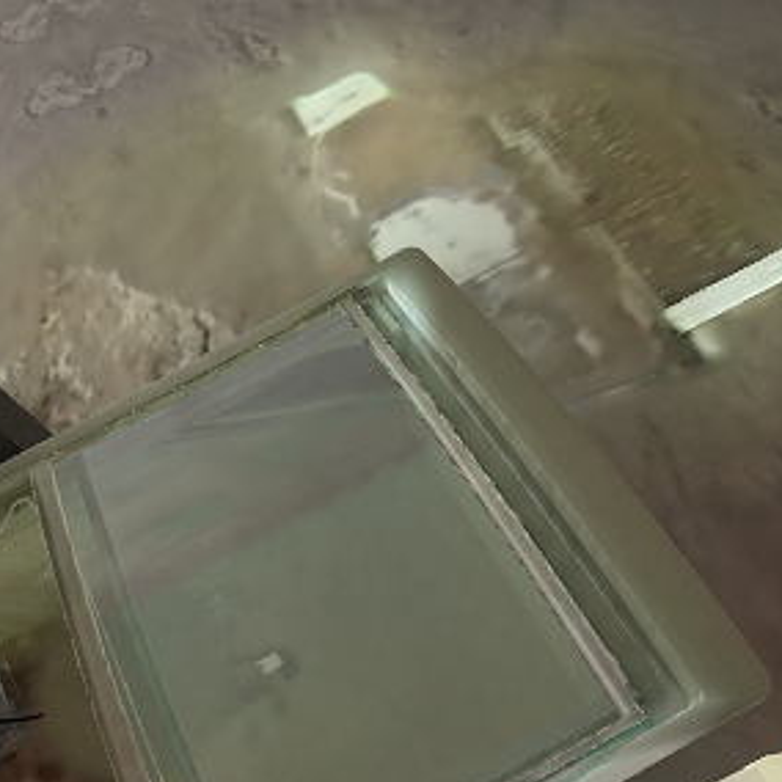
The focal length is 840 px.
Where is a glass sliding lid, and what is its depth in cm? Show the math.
Location: (414, 359)
Endpoints: (368, 291), (654, 698)
Size in pixels = √((654 - 368)² + (698 - 291)²) = 497 px
Actual size ≈ 60.1 cm
Depth = focal length · actual size / size in pixels = 840 · 60.1 / 497 = 101.6 cm
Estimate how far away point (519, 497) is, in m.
0.900
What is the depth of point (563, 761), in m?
0.776
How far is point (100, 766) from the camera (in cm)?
135.2
